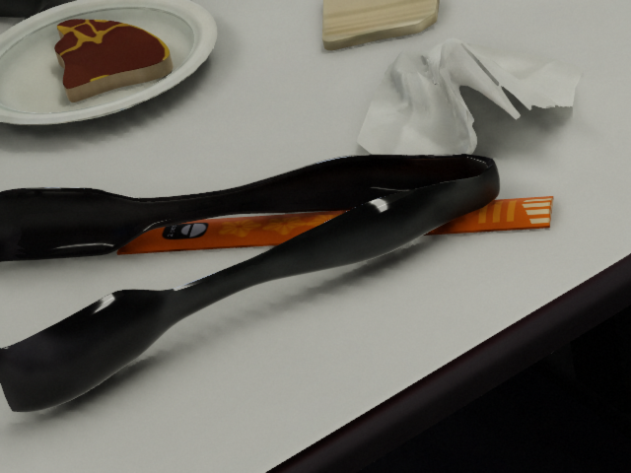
- What's the depth to point (x=444, y=2)?
- ~121.6 centimetres
- Say the depth of point (x=593, y=192).
- ~102.1 centimetres
- Compare the depth of point (x=440, y=331) and the toy steak at (x=125, y=52); which is closer to the camera?
- point (x=440, y=331)
- Any idea how far the white napkin at (x=434, y=104) is from the toy steak at (x=125, y=52)?
- ~20.8 centimetres
- From the camera, how far is the white napkin at (x=434, y=104)?
- ~110.5 centimetres
- How much distance separates the camera from point (x=436, y=291)?
- ~97.8 centimetres
- Guess how far point (x=528, y=147) is from the lens.
- ~106.7 centimetres
